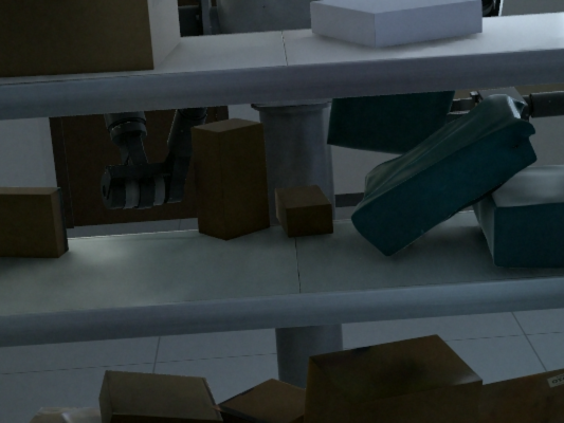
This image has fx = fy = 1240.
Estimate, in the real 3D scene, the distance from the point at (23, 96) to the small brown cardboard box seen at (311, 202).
2.0 feet
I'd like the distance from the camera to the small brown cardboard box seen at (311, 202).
7.3 feet
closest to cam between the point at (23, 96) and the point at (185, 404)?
The point at (23, 96)
